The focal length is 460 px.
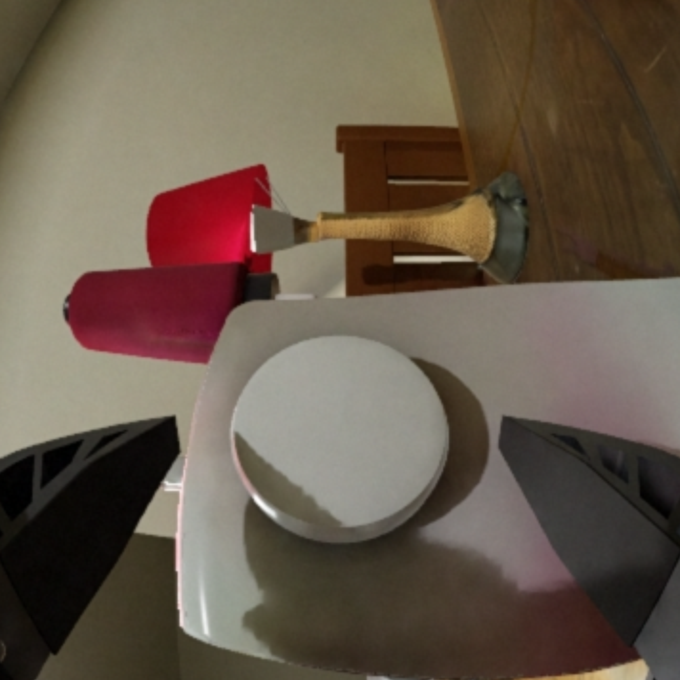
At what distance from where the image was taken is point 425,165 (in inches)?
31.01

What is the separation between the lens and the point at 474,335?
175 mm

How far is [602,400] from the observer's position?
15.7 centimetres

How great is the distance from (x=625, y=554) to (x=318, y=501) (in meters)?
0.076

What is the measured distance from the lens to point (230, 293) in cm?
19.9

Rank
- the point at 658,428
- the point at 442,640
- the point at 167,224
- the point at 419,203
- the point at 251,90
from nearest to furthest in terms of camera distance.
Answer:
the point at 442,640 < the point at 658,428 < the point at 167,224 < the point at 419,203 < the point at 251,90

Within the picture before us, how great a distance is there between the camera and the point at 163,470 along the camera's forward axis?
110mm

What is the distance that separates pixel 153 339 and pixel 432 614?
165mm

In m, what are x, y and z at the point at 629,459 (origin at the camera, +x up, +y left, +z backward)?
(-0.026, -0.057, -0.078)

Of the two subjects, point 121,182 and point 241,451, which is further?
point 121,182

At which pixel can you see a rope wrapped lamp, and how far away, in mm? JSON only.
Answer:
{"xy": [176, 232], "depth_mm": 495}

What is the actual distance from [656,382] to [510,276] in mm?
409

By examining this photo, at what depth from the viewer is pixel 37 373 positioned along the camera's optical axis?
1.232 metres

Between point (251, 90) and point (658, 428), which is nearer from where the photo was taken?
point (658, 428)

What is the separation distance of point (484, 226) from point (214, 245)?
32.1cm

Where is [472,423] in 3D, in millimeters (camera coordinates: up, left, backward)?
(-30, -46, -154)

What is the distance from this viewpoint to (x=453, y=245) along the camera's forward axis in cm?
55.9

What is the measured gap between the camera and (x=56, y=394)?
1.219 metres
